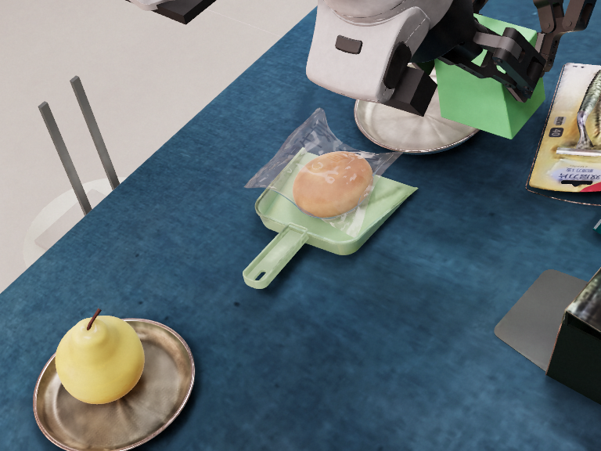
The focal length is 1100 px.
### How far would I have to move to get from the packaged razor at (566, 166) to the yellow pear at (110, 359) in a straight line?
Around 45.1 cm.

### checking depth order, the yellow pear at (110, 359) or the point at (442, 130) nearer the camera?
The yellow pear at (110, 359).

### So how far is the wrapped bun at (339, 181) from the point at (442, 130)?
Around 14.3 cm.

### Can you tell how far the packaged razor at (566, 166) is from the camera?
Around 101.6 cm.

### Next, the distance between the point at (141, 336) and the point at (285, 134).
Around 27.6 cm.

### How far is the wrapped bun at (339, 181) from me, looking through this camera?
Around 100.4 cm.

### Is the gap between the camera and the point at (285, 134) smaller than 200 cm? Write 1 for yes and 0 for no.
1

